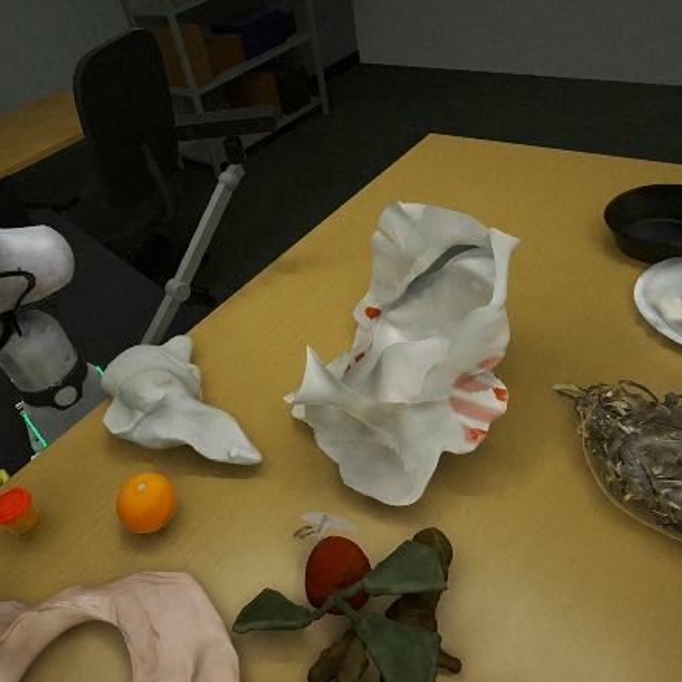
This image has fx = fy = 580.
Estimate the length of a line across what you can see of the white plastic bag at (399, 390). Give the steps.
Actual size ~ 36.4 cm
Endpoints: (346, 485), (491, 227)
Size in pixels = sqrt((491 - 346)**2 + (485 - 227)**2) = 296 px
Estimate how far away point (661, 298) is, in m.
0.855
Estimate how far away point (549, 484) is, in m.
0.670
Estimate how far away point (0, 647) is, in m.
0.593
